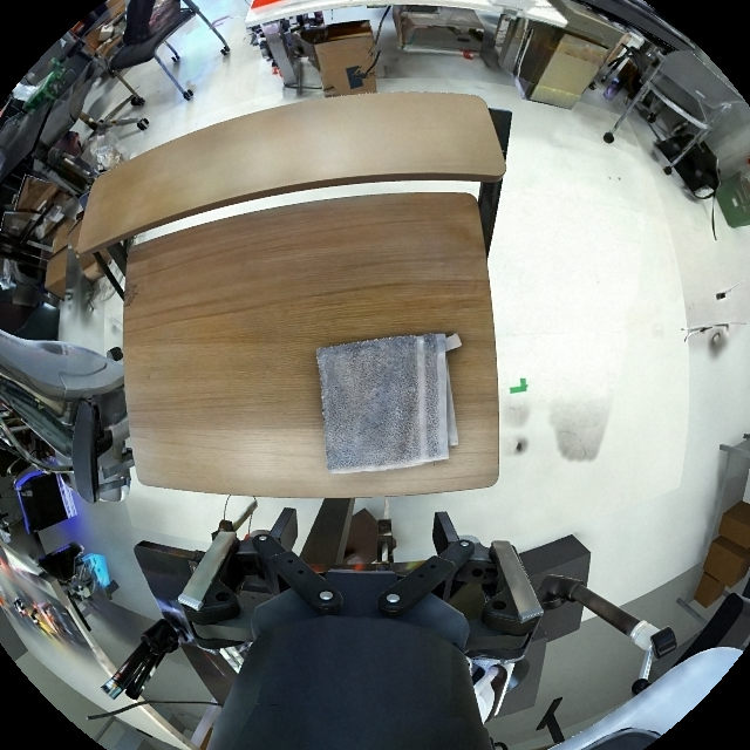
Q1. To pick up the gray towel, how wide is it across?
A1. 17.5 cm

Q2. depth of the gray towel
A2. 40.6 cm

